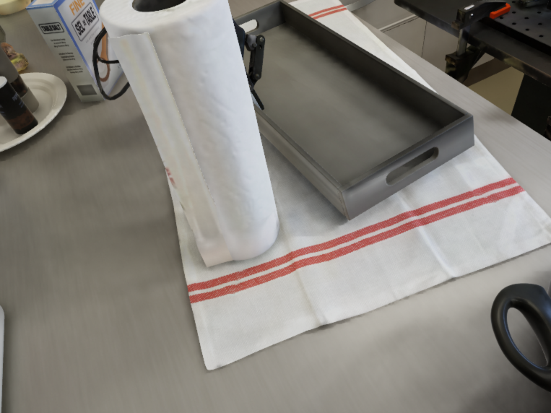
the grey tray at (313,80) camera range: 26 inches.
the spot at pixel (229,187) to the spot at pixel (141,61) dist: 6 inches.
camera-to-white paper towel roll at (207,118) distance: 13 inches.
